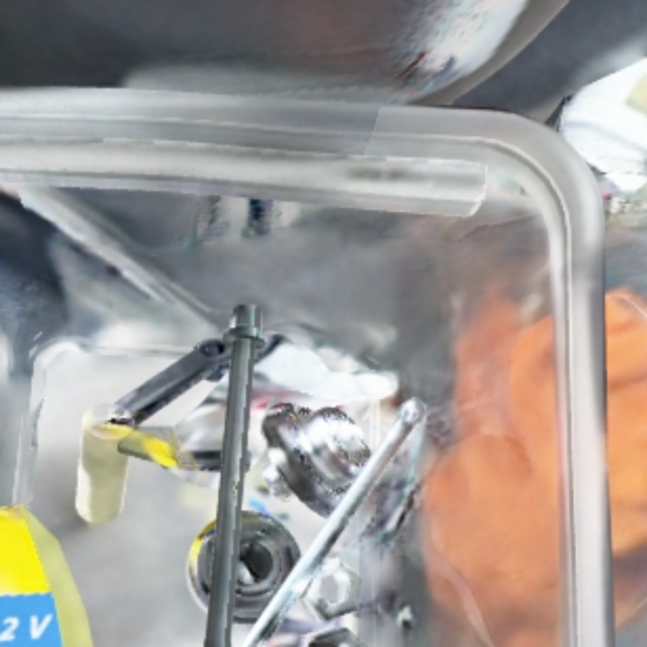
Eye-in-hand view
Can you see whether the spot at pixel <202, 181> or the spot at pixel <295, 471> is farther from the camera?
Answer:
The spot at pixel <295, 471>
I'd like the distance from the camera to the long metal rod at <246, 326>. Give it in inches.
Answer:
10.6in
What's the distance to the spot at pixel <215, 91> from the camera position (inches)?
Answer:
9.5in
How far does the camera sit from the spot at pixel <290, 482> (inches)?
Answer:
10.9in
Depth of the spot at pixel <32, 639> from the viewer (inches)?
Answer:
7.5in
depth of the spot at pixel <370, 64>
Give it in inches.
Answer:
9.9in
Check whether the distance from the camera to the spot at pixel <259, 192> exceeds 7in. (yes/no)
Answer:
Yes
